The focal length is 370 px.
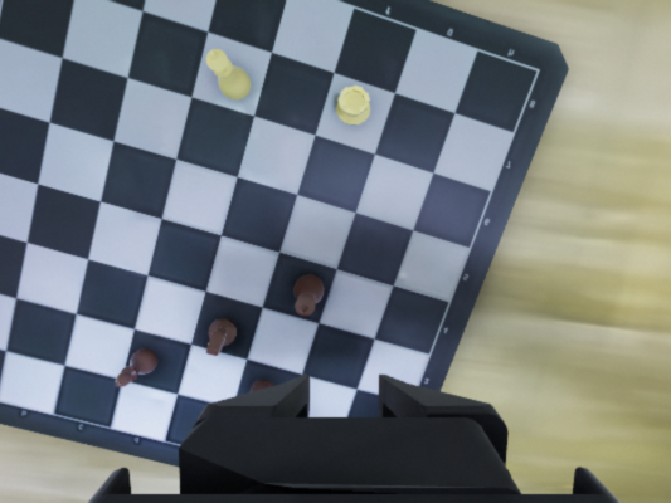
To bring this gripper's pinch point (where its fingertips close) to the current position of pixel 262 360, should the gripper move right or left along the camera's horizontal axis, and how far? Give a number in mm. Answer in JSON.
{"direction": "left", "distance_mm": 51}

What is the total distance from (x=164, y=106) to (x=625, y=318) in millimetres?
331

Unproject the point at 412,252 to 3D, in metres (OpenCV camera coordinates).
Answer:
(0.047, 0.000, 0.226)

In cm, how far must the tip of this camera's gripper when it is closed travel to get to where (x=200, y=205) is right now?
13.4

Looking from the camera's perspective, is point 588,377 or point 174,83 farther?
point 588,377

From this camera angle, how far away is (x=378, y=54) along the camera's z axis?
209 millimetres

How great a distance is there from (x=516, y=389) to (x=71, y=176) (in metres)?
0.323

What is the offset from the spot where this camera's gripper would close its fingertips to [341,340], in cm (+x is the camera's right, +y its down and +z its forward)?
(0.0, -0.6, 6.7)

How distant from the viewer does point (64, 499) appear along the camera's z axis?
0.895 ft

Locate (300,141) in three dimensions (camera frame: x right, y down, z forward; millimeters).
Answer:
(-21, -65, 215)

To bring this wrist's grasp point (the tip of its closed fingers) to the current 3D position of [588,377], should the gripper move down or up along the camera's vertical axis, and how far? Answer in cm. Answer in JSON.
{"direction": "down", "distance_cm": 2.8}

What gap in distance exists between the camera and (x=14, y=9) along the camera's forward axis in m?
0.203

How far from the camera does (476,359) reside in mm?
259

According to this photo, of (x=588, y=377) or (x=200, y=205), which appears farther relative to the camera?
(x=588, y=377)

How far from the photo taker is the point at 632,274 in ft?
0.823

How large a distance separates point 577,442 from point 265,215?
0.278 meters

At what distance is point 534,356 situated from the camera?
25.9 centimetres

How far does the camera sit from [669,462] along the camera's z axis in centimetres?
27.4

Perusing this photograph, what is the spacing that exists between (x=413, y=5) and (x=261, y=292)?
0.187m

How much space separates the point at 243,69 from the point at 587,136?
0.716 feet

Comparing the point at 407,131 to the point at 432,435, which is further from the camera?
the point at 407,131

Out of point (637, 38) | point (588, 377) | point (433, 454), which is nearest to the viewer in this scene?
point (433, 454)

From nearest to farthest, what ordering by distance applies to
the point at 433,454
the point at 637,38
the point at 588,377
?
1. the point at 433,454
2. the point at 637,38
3. the point at 588,377

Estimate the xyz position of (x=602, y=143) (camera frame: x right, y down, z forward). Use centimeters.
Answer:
(17.3, -7.0, 23.7)

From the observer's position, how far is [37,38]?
205 millimetres

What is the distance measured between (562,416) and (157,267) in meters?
0.298

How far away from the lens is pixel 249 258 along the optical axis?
0.226 metres
